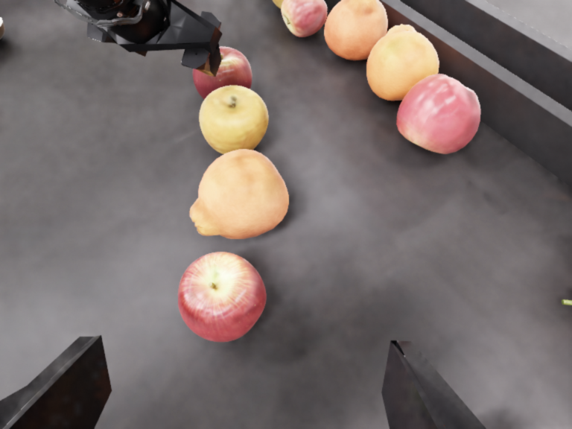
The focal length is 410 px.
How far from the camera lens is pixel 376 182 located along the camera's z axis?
51.6cm

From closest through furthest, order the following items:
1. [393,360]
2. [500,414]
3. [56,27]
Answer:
[393,360] → [500,414] → [56,27]

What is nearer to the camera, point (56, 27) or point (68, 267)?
point (68, 267)

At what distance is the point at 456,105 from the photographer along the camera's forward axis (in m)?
0.468

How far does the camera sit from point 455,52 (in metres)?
0.572

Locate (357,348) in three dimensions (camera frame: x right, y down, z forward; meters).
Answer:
(0.069, 0.128, 0.395)

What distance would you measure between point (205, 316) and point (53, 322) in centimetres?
17.3

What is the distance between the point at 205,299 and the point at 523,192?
0.414 meters

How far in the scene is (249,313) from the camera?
34.3 centimetres

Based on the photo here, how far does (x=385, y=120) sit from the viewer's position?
58.2 cm

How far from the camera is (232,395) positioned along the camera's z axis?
1.206 ft

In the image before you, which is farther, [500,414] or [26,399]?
[500,414]

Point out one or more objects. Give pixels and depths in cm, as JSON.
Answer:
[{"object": "yellow apple", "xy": [223, 122], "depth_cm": 47.0}, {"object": "orange tangelo", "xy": [241, 188], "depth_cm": 38.9}]

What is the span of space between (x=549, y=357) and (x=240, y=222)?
32.6 centimetres

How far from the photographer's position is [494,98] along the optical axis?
55.4 centimetres

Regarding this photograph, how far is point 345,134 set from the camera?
56.3 cm

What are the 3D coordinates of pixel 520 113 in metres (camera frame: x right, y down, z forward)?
(0.304, -0.131, 0.533)

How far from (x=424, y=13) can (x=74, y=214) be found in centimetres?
63.1
